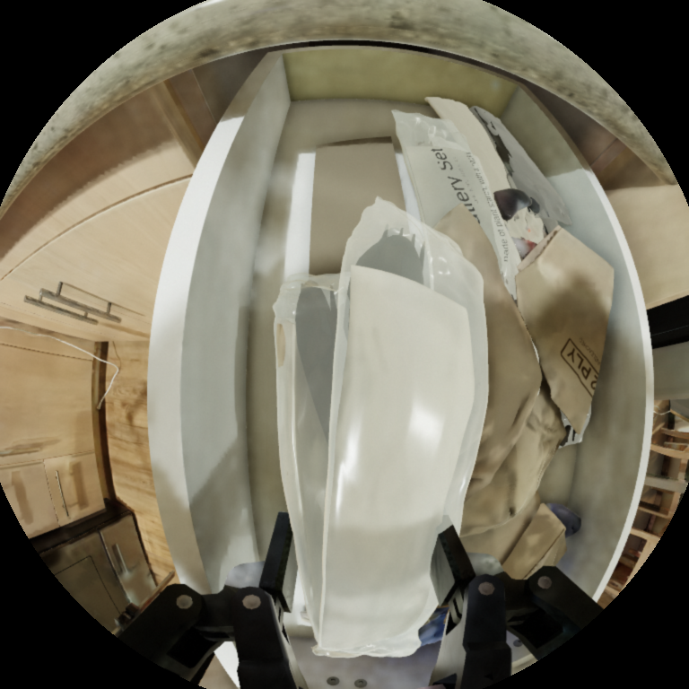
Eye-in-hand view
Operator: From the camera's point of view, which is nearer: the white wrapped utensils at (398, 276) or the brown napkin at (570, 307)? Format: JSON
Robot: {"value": "white wrapped utensils"}
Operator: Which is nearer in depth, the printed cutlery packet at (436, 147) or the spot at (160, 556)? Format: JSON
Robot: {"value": "printed cutlery packet at (436, 147)"}
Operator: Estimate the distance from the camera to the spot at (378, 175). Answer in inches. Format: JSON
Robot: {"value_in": 5.1}
